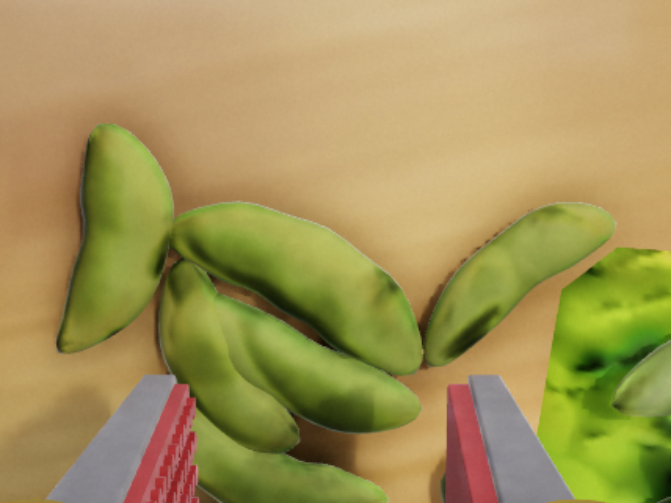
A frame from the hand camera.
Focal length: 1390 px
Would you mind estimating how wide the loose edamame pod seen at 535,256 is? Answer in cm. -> Something like 1.2 cm.
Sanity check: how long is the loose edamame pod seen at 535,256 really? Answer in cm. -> Looks like 3.8 cm.
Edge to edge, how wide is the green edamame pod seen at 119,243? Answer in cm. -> My estimate is 1.5 cm.
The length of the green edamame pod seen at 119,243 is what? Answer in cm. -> Approximately 3.6 cm.
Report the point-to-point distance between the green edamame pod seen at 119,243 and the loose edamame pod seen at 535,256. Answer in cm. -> I'd say 7.2 cm.
